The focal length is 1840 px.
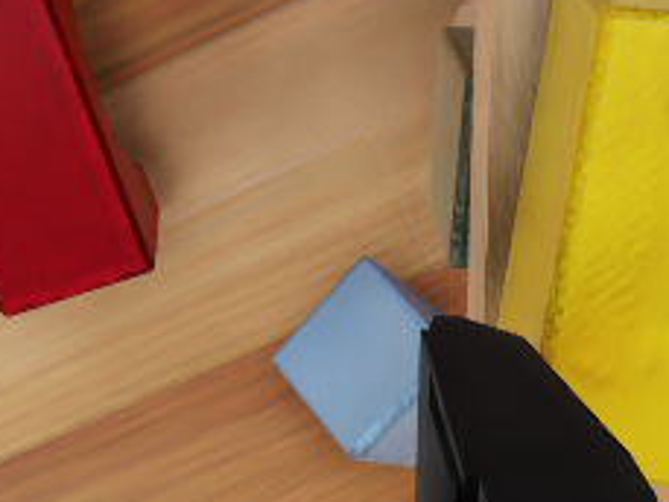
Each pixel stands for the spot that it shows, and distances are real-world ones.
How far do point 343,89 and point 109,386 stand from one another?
0.078 meters

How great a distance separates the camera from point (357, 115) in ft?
1.147

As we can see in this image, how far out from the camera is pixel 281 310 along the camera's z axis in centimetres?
36.5

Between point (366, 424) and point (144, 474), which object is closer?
point (366, 424)

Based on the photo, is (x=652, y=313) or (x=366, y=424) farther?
(x=366, y=424)

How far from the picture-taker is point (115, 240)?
32.4 cm

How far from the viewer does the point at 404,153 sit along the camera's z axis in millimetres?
353

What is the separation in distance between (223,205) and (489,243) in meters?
0.111

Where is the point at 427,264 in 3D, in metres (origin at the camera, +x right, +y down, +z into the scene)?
(0.018, 0.003, 0.362)

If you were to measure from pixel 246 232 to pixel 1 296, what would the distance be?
54 millimetres

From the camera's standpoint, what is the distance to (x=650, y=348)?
0.228m

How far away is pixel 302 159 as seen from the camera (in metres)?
0.352

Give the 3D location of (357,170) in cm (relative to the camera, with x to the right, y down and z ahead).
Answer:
(0.4, -1.5, 35.4)

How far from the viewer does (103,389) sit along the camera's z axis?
369 mm

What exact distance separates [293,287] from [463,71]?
0.353ft

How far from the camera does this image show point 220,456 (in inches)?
14.83

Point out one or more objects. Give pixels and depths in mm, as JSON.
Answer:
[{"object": "red arch", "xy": [30, 91], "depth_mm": 312}, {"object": "green block", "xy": [460, 126], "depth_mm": 264}]
